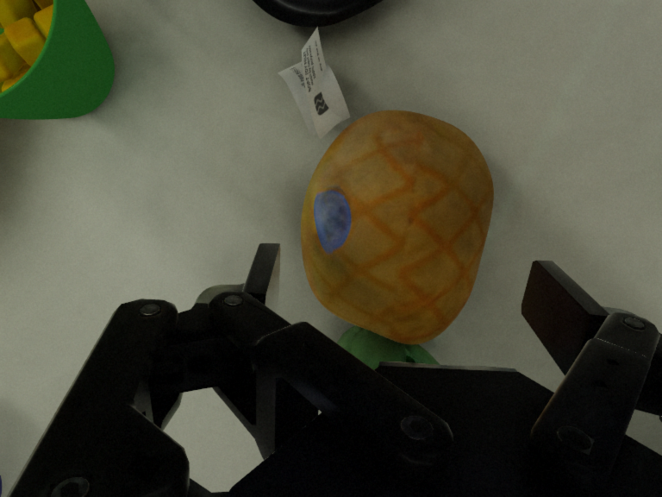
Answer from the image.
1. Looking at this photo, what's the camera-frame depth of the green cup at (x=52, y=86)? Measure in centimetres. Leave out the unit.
18
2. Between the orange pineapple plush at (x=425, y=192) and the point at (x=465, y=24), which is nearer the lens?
orange pineapple plush at (x=425, y=192)
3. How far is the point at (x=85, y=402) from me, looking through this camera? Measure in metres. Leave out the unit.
0.08
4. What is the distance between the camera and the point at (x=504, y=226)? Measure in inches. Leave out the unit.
10
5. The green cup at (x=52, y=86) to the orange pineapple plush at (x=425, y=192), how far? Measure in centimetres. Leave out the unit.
15
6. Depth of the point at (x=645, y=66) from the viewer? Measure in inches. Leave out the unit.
10
